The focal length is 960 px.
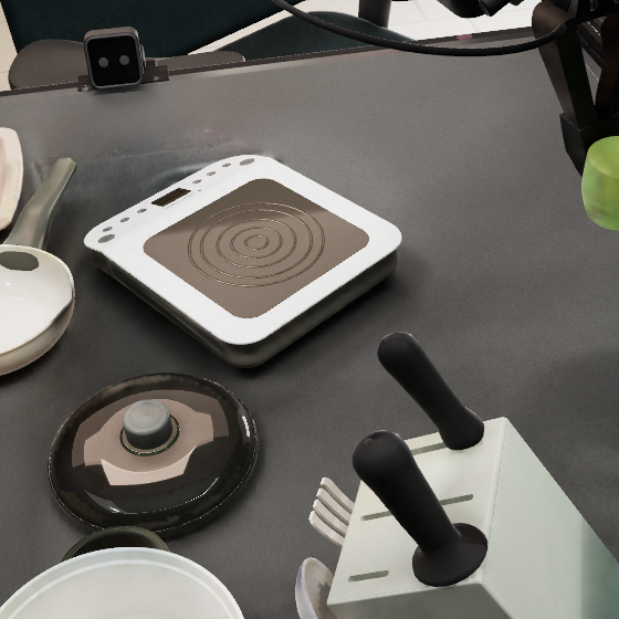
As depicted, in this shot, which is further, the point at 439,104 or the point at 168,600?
the point at 439,104

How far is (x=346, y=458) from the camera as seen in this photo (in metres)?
0.532

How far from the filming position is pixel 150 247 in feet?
2.052

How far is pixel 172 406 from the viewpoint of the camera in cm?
54.0

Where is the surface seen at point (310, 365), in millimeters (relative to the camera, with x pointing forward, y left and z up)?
(588, 0, -34)

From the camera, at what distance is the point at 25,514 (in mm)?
514

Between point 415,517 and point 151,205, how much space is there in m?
0.413

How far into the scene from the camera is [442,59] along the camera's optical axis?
87.4cm

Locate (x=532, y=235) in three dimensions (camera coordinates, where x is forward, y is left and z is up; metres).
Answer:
(0.673, -0.156, 0.051)

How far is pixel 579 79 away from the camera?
0.390 m

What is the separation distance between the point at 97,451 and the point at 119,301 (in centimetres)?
14.8

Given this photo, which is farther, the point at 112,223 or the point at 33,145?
the point at 33,145

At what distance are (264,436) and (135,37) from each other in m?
0.437

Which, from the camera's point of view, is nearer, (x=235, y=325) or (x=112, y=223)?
(x=235, y=325)

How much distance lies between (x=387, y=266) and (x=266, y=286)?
0.084m

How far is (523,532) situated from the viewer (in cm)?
35.2

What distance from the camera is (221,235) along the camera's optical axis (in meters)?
0.630
